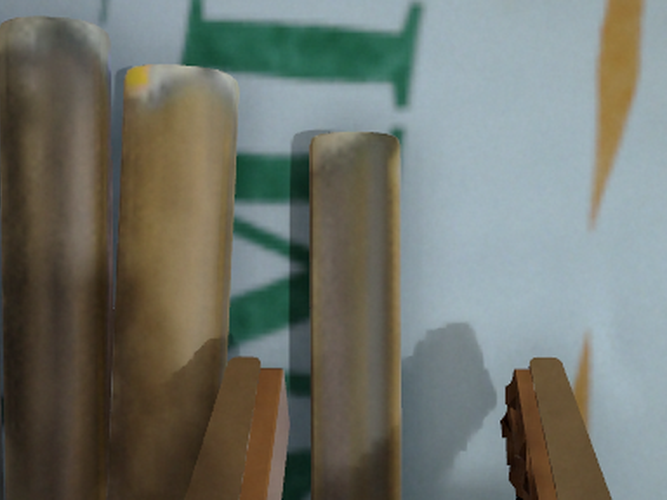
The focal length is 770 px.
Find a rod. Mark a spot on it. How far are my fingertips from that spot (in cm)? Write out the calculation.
Where the fingertips would meet: at (394, 395), depth ≈ 10.6 cm
Rod: at (369, 443), depth ≈ 11.0 cm
Forward = object depth - fingertip depth = 11.0 - 10.6 = 0.4 cm
Right of the fingertips ≈ -0.4 cm
Down from the fingertips ≈ 0.8 cm
Distance = √(forward² + right² + down²) = √(0.4² + (-0.4)² + 0.8²) = 1.0 cm
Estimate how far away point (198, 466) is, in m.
0.089
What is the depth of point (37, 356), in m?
0.111
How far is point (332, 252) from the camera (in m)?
0.111
